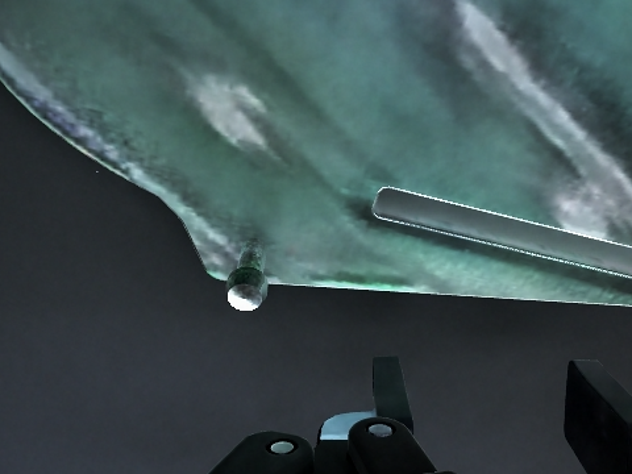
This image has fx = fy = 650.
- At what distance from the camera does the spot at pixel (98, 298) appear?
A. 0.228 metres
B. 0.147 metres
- A
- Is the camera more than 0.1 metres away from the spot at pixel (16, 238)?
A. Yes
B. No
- A
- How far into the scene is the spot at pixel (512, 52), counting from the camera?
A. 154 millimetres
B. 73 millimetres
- A
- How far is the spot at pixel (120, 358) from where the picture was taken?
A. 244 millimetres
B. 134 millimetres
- A
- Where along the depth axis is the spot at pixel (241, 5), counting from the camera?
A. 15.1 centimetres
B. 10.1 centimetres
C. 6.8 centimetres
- A
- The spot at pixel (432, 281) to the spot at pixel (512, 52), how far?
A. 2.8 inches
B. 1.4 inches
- A
